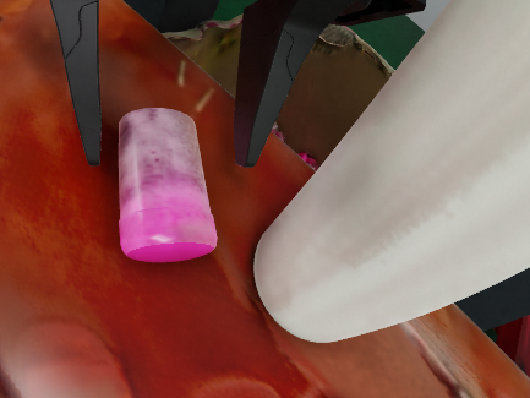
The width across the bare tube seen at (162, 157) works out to 3.5 cm.
